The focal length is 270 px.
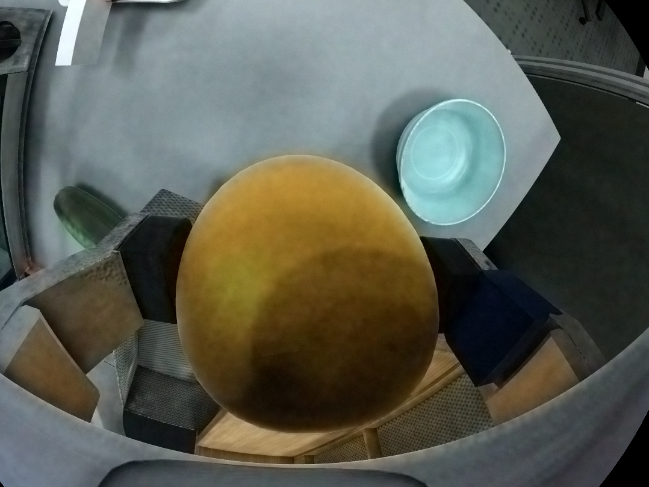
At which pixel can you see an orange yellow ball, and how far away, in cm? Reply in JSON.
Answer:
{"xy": [297, 247], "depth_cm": 3.0}

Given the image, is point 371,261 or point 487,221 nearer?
point 371,261

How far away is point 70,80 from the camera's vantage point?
0.147m

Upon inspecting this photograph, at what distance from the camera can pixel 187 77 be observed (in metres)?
0.187

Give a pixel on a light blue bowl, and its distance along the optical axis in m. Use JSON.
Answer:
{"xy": [440, 173], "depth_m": 0.278}

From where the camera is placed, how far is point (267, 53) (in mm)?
189

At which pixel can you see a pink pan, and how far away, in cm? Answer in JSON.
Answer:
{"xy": [86, 34], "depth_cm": 9.5}

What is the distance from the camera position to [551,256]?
37.9 cm

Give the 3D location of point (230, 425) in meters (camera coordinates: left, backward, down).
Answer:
(0.080, -0.190, 0.165)

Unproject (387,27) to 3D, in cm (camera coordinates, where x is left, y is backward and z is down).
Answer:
(-6.4, -18.7, -20.1)

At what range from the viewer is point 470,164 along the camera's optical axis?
0.268m

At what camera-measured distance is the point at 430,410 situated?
18.3 cm

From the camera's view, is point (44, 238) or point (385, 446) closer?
point (385, 446)

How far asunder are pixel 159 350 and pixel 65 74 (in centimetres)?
33.7

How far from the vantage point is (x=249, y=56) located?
18.8cm

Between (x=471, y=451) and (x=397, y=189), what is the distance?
292 mm

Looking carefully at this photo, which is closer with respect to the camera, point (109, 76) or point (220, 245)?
point (220, 245)

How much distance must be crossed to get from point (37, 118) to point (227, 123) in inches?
10.00

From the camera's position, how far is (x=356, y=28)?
18.6 centimetres

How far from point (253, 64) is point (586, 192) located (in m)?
0.586
